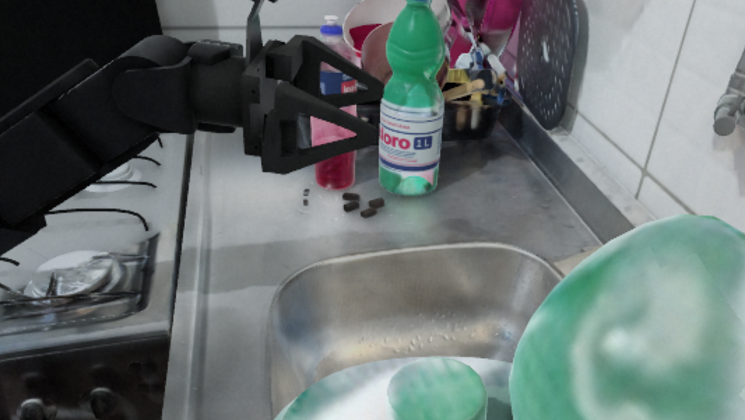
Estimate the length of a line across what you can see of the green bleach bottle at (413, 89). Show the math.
Real size ≈ 25.6 cm
Endpoints: (404, 195), (421, 4)
Apparent size = √((421 - 404)² + (195 - 4)²) = 192 px
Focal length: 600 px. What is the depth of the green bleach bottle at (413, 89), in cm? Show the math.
Depth = focal length · real size / apparent size = 600 · 25.6 / 192 = 80.0 cm
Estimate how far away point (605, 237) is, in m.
0.811
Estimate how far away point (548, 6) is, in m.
0.904
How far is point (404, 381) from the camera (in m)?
0.066
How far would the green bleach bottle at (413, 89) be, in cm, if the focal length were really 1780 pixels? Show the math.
Depth = focal length · real size / apparent size = 1780 · 25.6 / 192 = 237.3 cm
